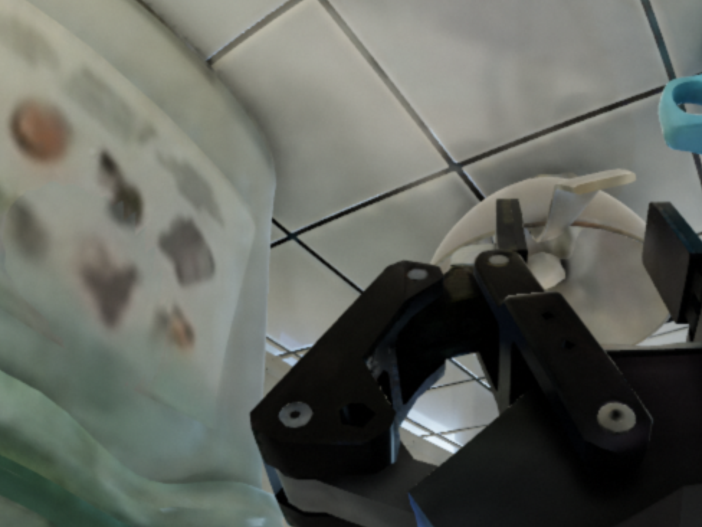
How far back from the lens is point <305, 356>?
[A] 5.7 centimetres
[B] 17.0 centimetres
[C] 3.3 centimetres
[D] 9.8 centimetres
D
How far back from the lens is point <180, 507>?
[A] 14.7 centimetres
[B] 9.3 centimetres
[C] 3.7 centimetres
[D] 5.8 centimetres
A
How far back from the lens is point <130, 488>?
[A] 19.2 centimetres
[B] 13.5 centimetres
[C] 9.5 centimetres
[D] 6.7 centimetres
B
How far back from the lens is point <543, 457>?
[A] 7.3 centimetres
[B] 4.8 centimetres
A
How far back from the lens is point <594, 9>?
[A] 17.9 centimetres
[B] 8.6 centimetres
A
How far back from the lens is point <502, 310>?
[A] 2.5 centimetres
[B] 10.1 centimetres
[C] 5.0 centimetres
B
